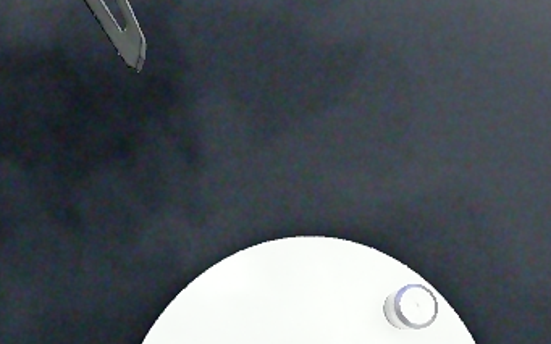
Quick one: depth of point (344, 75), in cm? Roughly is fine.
Approx. 19 cm
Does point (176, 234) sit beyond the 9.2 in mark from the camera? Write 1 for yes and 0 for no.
0
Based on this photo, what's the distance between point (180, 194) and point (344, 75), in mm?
Approx. 102 mm
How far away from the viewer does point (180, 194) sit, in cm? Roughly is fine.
Approx. 17 cm
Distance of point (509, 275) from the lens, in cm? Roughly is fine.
Approx. 13 cm
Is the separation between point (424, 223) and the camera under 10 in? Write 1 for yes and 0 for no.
1
